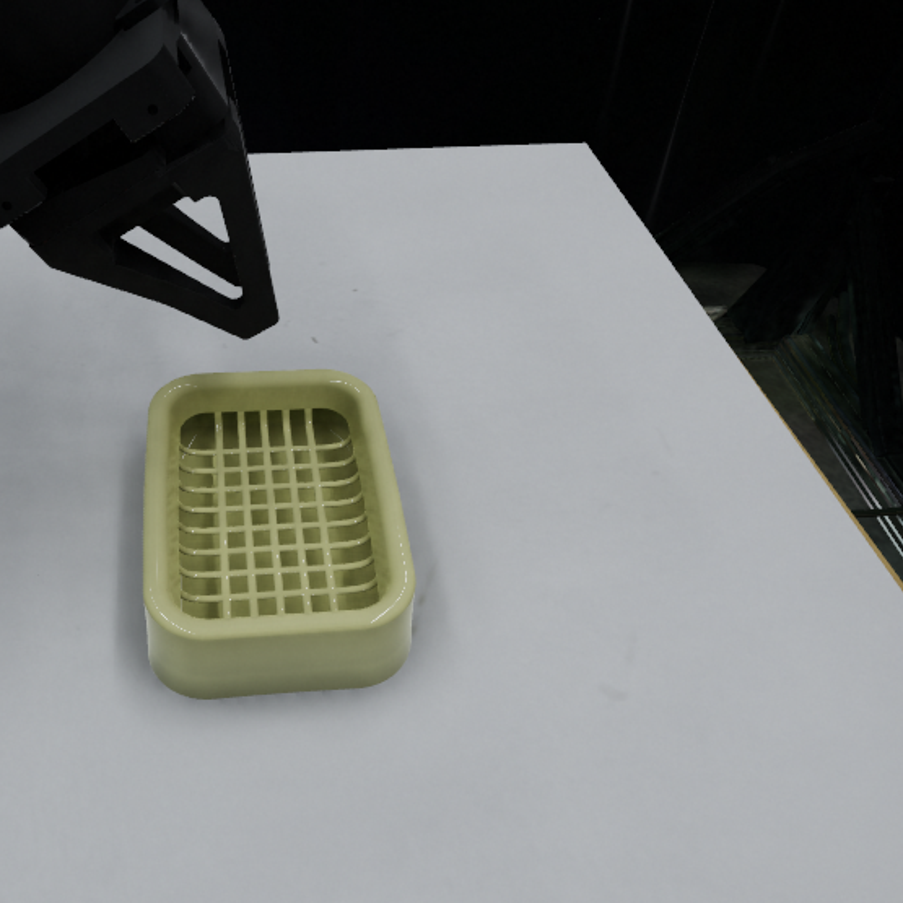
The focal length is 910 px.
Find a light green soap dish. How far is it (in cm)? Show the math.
Location: (384, 627)
Opposite edges: (143, 538), (406, 528)
Size in pixels = √((406 − 143)² + (538 − 528)²) = 263 px
Real size ≈ 8.5 cm
Depth = focal length × real size / size in pixels = 910 × 8.5 / 263 = 29.4 cm
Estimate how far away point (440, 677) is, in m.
0.301
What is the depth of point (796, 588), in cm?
33.4
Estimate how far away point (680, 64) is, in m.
1.327
